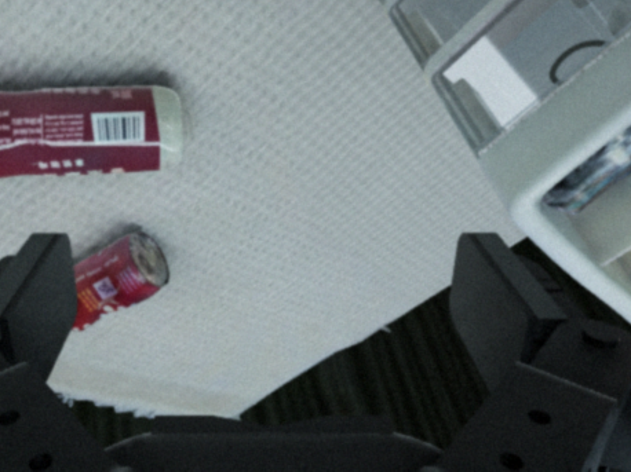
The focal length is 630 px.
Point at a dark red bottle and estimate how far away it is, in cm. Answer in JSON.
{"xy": [68, 134], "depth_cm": 37.3}
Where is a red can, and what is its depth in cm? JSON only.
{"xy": [137, 280], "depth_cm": 48.0}
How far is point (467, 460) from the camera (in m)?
0.067
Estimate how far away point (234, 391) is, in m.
0.734
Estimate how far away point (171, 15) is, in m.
0.382
